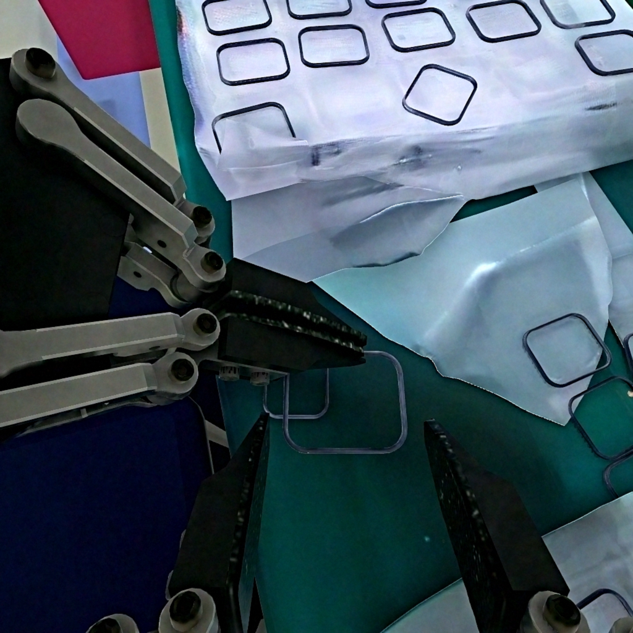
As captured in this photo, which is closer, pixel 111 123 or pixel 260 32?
pixel 111 123

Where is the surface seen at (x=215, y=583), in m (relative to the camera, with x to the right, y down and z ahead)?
(-0.020, 0.052, 0.080)

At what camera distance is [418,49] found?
0.847 ft

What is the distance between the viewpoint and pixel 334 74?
0.251m

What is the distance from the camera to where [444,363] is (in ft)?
0.769

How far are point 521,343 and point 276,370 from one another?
0.585 ft

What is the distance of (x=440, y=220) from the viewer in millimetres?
253

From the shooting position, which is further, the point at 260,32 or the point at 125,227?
the point at 260,32

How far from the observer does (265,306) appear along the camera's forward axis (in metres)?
0.116

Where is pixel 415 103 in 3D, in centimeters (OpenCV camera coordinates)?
(5.9, -12.7, 24.2)

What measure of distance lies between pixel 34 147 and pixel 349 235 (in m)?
0.181

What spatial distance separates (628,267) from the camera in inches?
10.17

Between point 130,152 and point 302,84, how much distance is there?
0.185 meters

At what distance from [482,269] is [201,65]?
0.711ft

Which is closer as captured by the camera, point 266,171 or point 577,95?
point 266,171

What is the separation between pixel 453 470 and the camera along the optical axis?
10.6 centimetres

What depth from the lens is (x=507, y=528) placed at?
0.296 ft

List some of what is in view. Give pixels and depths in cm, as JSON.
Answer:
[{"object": "dark frame ring", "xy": [404, 420], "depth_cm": 14.2}]
